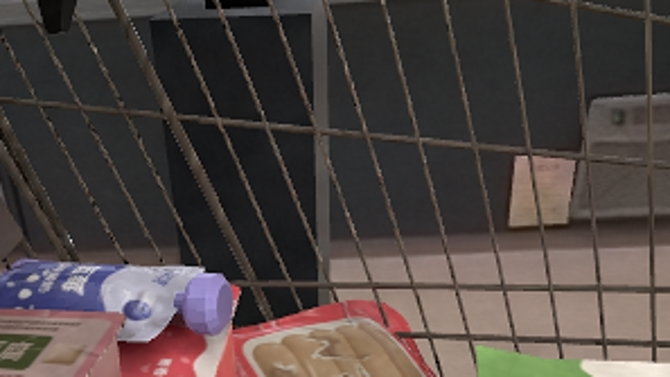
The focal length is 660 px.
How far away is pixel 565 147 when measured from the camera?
1.415 m

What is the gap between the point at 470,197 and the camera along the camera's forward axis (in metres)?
1.445

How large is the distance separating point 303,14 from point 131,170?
35.78 inches

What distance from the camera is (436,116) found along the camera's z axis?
1.364 meters

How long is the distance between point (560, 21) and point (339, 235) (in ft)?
1.956

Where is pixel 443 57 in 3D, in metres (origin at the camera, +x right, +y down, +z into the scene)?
(0.202, -0.249, 1.316)

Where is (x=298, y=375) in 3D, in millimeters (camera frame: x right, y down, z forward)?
(-21, 109, 381)

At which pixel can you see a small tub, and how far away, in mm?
[55,357], 268 mm

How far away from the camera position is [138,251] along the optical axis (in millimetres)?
1437

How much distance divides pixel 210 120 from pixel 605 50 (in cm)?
111.0

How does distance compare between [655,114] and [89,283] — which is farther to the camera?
[655,114]

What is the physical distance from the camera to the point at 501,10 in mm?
1289

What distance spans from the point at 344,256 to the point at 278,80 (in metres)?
0.952

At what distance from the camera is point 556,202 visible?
1461mm

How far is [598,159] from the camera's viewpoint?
398 mm

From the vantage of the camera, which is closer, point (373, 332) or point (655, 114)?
point (373, 332)

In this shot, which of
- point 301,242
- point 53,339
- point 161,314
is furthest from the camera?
point 301,242

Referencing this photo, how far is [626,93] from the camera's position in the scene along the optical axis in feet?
4.521
